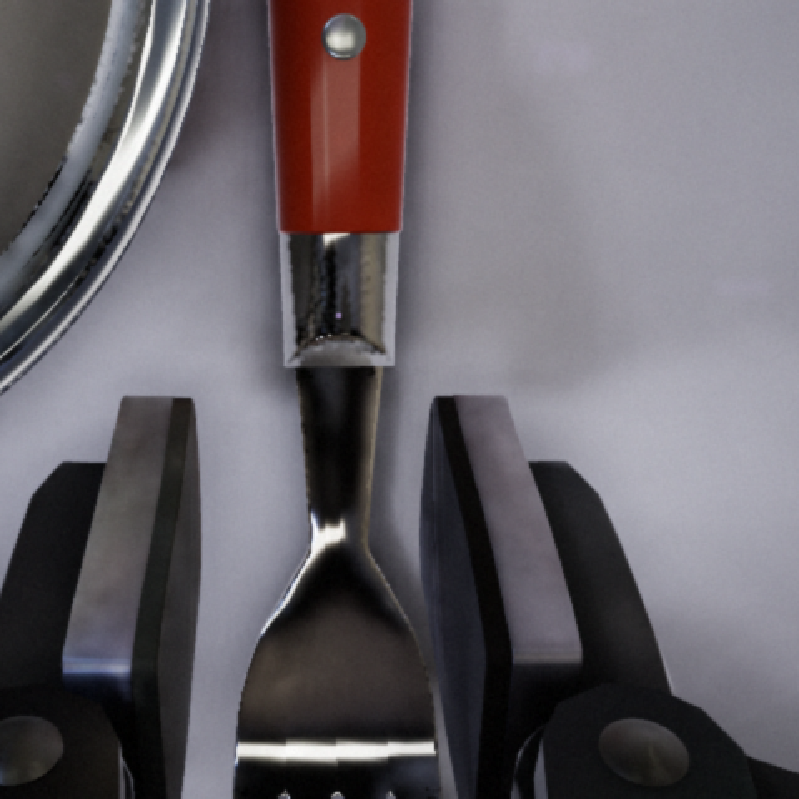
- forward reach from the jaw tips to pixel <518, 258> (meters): 0.03
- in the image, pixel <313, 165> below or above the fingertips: above
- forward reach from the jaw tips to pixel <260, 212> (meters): 0.03
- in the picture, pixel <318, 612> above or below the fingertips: below
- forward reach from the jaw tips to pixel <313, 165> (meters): 0.02
